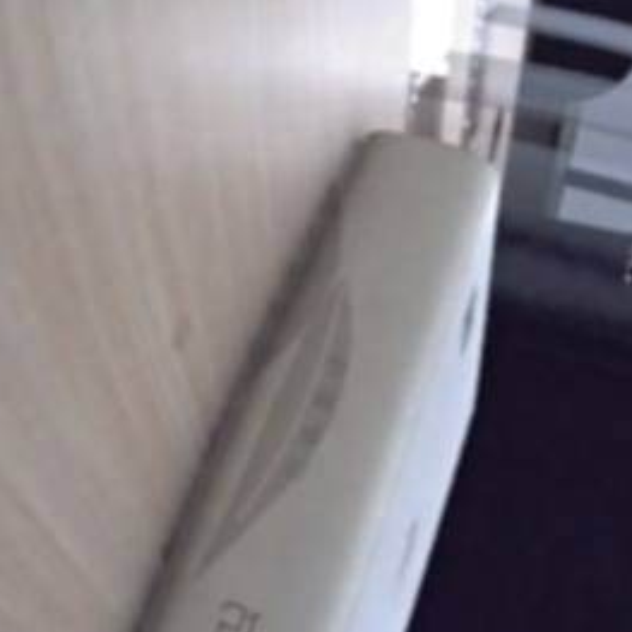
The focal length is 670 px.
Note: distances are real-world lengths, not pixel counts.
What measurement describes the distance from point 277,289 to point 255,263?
0.052ft

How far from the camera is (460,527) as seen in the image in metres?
1.447

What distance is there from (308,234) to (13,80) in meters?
0.105

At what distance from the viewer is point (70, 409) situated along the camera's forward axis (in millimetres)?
92

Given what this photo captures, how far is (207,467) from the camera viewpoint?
13.8 cm

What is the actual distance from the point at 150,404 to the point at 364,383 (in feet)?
0.156

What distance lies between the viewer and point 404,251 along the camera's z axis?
158mm

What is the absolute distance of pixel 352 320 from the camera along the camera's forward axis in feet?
0.488

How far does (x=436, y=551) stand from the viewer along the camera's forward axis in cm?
140.8

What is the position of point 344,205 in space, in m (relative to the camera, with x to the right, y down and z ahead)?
(0.007, -0.028, 0.169)

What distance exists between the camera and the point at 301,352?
0.479 ft

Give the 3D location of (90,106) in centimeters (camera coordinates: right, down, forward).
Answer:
(-2.9, -2.7, 8.2)

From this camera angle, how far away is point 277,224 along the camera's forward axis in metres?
0.148

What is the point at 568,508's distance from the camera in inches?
56.59

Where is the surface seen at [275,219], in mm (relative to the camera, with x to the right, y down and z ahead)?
(-9, -21, 146)

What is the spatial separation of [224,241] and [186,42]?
1.61 inches
